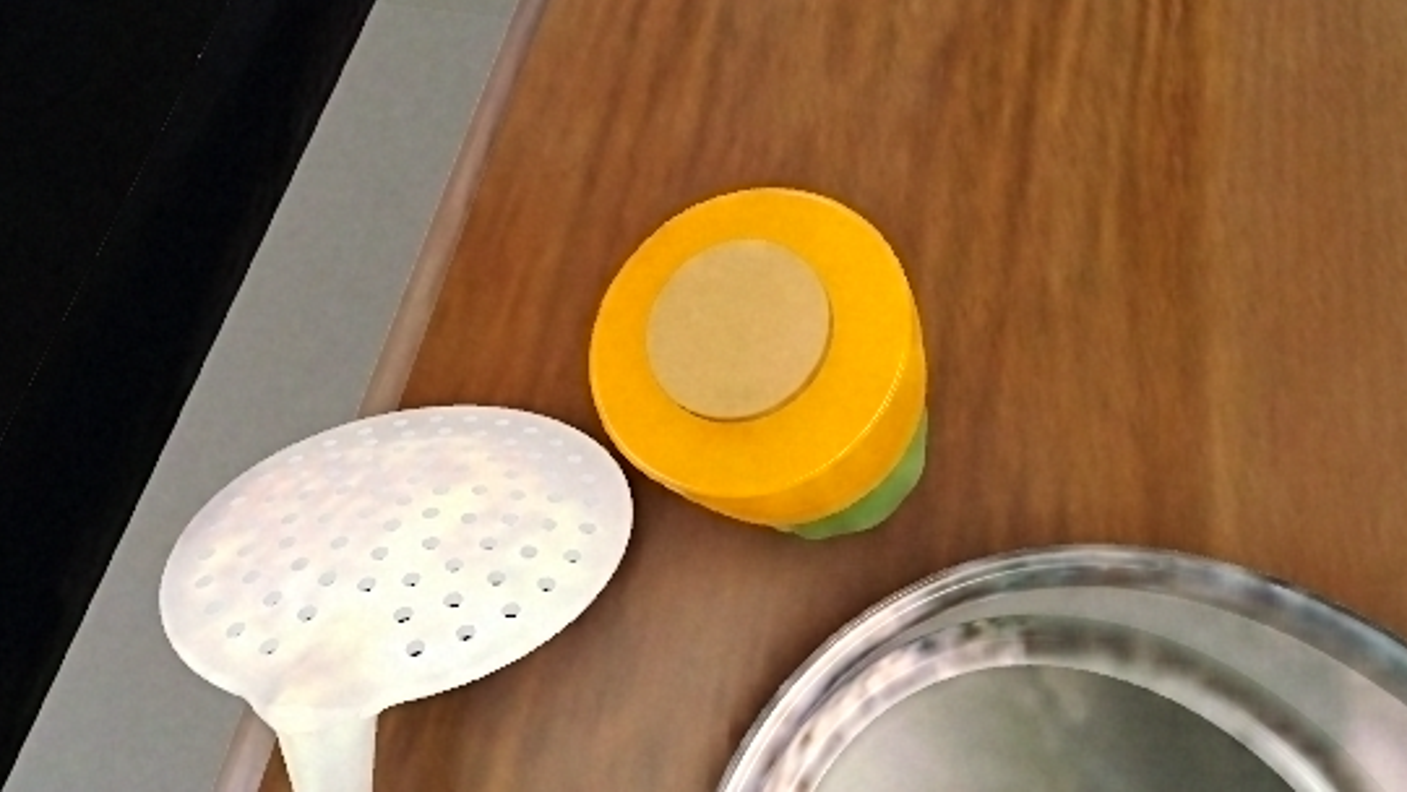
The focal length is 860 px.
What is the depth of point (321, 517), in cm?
11.2
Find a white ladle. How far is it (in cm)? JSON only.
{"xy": [340, 496], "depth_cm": 11.5}
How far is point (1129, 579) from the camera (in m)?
0.096
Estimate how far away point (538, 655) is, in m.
0.125
